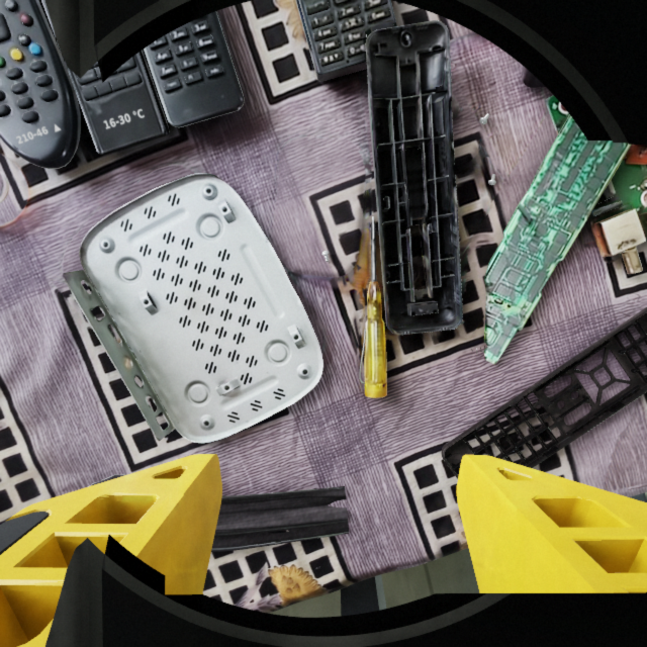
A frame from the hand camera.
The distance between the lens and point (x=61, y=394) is 31.0 centimetres.
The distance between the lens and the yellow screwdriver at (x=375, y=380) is 29.3 centimetres.
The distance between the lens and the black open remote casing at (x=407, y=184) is 27.5 centimetres.
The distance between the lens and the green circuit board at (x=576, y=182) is 28.0 centimetres.
